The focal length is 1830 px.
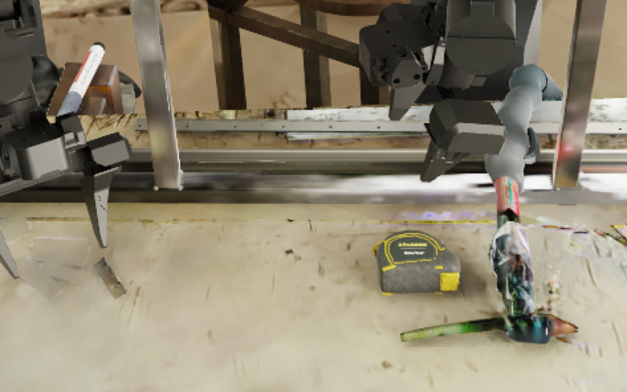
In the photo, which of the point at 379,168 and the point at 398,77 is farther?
the point at 379,168

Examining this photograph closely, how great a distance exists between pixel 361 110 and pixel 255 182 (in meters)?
0.177

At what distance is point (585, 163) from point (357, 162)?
0.226m

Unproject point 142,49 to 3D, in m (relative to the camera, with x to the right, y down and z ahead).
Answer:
(-0.154, -0.132, 1.655)

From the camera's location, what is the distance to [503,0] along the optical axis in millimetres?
1504

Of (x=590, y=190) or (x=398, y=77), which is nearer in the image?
(x=398, y=77)

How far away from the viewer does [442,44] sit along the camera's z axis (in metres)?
1.573

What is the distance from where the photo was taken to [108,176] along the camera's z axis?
1.720m

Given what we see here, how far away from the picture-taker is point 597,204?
1.818 meters

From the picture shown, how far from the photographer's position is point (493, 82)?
6.777 ft

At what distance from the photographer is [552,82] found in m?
1.964

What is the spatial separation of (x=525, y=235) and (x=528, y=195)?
0.084 meters

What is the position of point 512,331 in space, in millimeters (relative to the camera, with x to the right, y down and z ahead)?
(181, 124, 1671)

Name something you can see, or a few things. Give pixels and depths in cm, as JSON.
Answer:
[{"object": "white marker pen", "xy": [96, 53], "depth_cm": 208.4}]

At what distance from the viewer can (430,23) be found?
159.4 cm

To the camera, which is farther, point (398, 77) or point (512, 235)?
point (512, 235)

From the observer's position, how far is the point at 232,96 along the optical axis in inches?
99.78

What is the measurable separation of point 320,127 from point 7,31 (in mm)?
383
